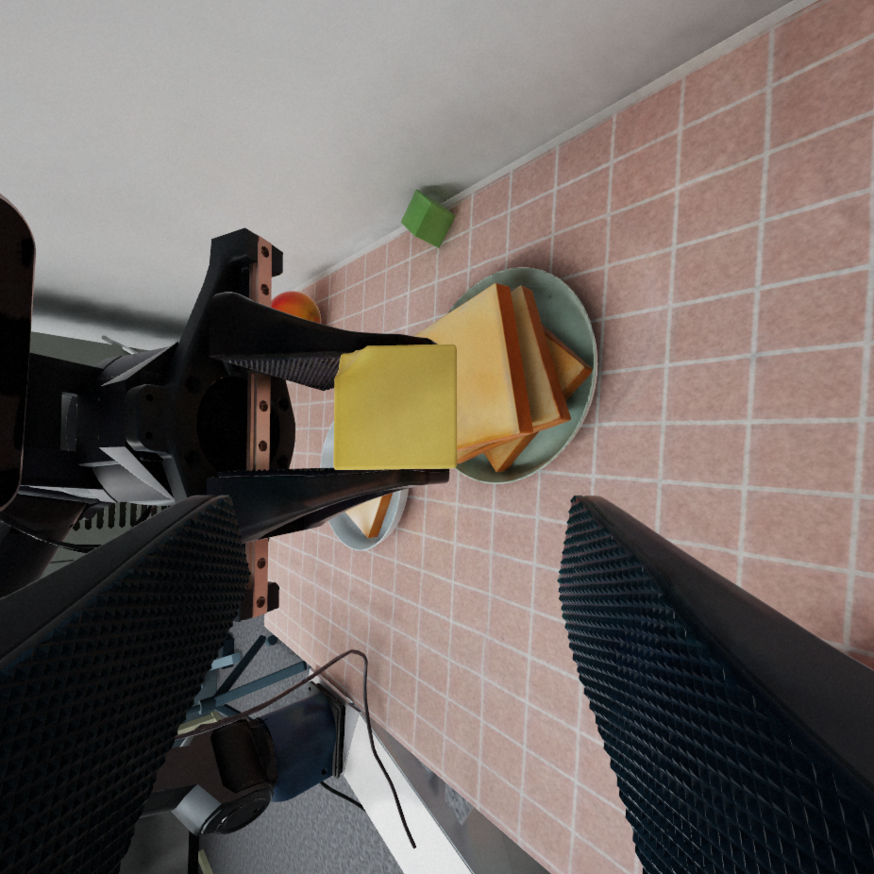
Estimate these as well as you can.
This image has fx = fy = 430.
I'm about to grab the green cube block at pixel <428, 221>. How wide is it?
Answer:
About 1.9 inches.
What's the depth to the green cube block at pixel <428, 221>?
Answer:
That's 17.0 inches.
How much is the width of the yellow block at pixel <403, 398>?
Answer:
Approximately 1.3 inches.
What's the depth to the yellow block at pixel <403, 398>?
Answer:
Looks like 4.7 inches.
